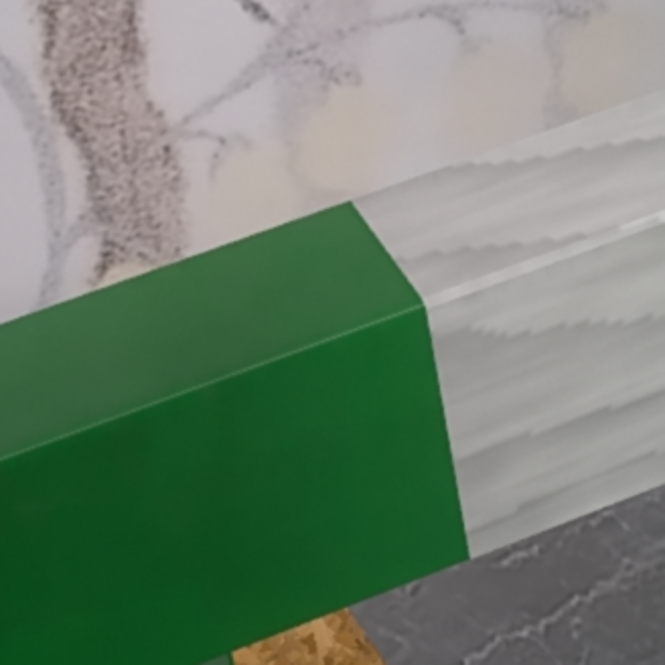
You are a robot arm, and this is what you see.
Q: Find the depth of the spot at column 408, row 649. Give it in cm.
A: The camera is 41.4 cm from the spot at column 408, row 649.
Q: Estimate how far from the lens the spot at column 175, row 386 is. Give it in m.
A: It's roughly 0.049 m from the lens.
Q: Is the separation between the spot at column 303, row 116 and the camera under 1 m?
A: Yes
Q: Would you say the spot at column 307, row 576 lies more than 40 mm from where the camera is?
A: Yes
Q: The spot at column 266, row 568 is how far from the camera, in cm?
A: 5.5 cm, roughly.
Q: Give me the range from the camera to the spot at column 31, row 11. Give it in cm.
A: That's 40.4 cm.
